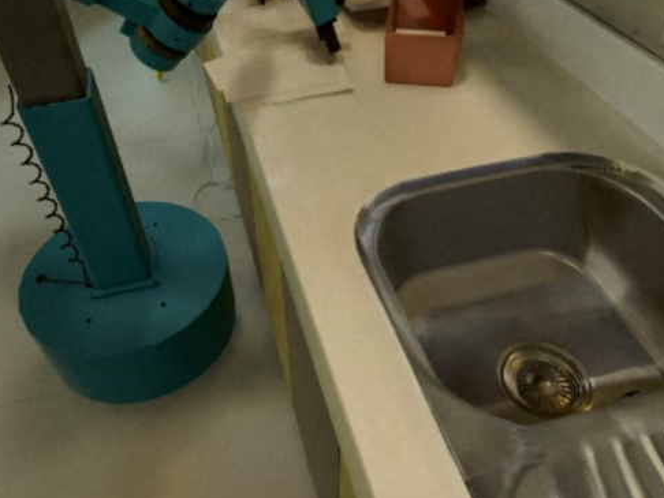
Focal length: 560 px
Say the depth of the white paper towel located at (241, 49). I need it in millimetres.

~1082 millimetres.

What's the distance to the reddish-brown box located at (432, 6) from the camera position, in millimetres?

~1082 millimetres.

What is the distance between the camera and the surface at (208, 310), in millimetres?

~1421 millimetres.

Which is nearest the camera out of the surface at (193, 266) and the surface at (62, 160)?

The surface at (62, 160).

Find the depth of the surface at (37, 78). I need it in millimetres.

~1010 millimetres.

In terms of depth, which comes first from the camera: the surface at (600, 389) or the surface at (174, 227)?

The surface at (600, 389).

